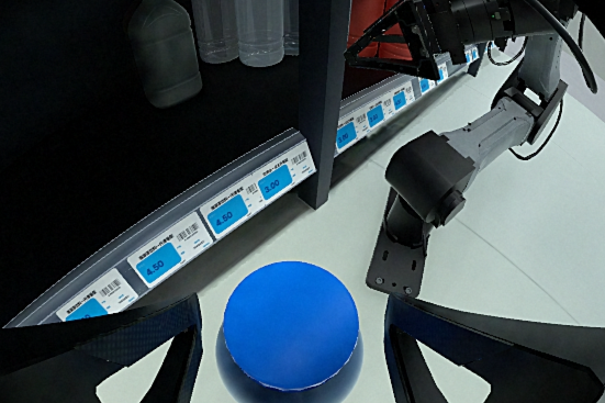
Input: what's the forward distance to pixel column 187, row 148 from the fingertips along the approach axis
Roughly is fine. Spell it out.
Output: Twenty-five centimetres.
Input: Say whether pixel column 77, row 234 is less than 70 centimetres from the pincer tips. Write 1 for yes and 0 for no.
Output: 1
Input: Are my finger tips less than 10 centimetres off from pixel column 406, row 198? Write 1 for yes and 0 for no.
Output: 0
